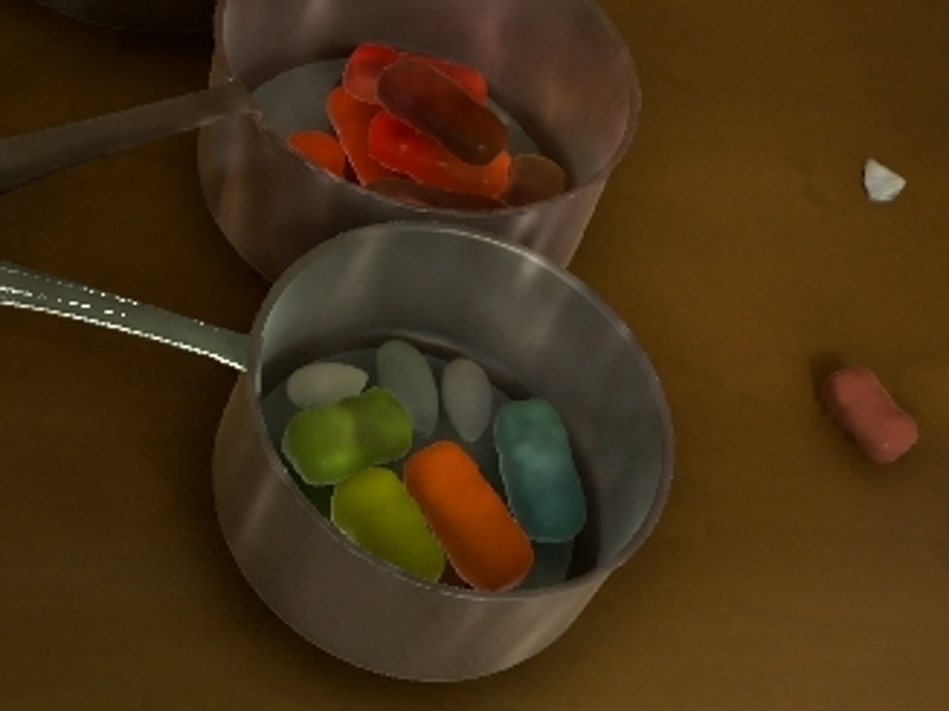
[request] Width of the jelly sweet at <416, 91> please.
[reply] roughly 1.1 centimeters
[request] how long is the thing, the jelly sweet at <416, 91>
[reply] roughly 2.4 centimeters
[request] How far does the camera sit from the pumpkin seed at <474, 390>?
[reply] roughly 23.0 centimeters
